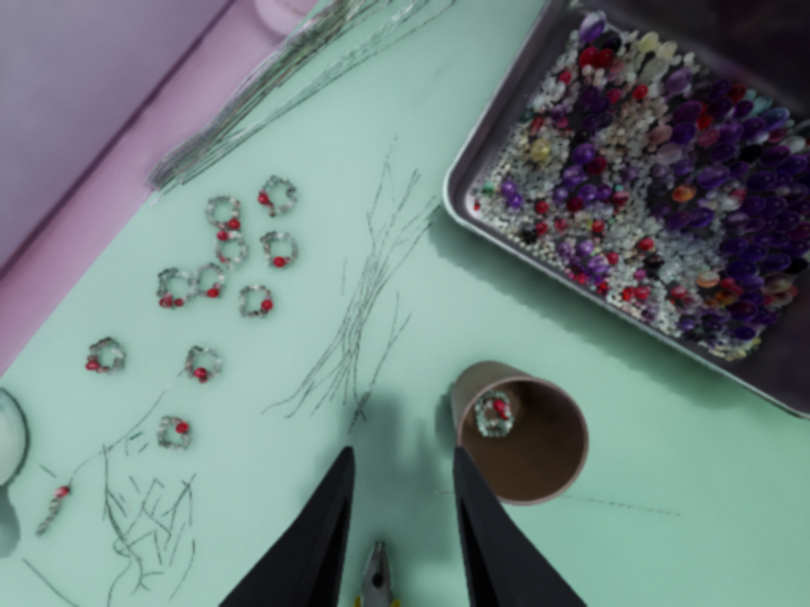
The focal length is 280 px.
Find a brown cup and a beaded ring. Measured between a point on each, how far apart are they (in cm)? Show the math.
Brown cup: pixel (556, 462), depth ≈ 15.2 cm
Beaded ring: pixel (189, 369), depth ≈ 20.6 cm
Offset across the image ≈ 24.3 cm
Depth offset = 20.6 - 15.2 = 5.4 cm
Straight-line distance = sqrt(offset across the image^2 + depth offset^2) = sqrt(24.3^2 + 5.4^2) = 24.9 cm
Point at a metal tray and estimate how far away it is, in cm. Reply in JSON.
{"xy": [741, 35], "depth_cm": 17.2}
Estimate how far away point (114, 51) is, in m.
0.173
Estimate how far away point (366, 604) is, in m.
0.198
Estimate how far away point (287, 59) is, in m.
0.200
